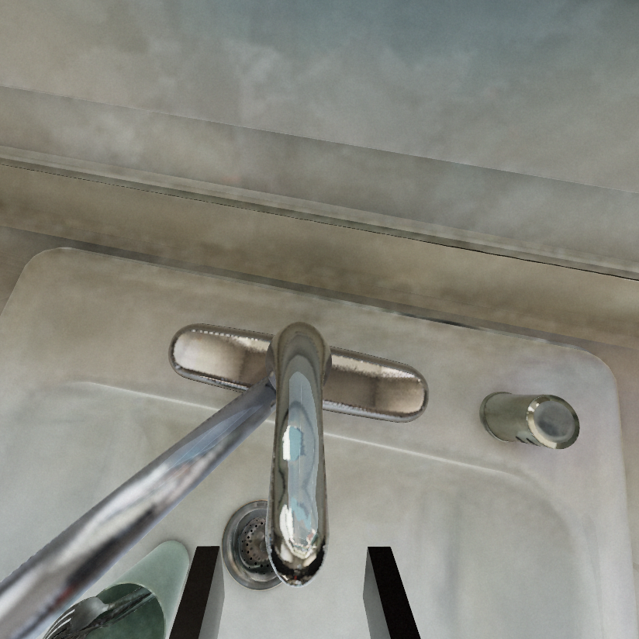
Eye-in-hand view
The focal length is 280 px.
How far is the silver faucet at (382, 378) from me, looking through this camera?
Close to 26.9 cm.
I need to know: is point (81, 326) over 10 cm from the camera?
Yes
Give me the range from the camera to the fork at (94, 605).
25.1 cm from the camera.
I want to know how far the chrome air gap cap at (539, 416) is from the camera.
Its depth is about 23.6 cm.
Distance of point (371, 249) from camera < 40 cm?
Yes
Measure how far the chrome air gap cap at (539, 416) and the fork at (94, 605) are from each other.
Roughly 45.3 cm in a straight line.
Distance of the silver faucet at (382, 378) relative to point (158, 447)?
About 37.2 cm, straight-line.
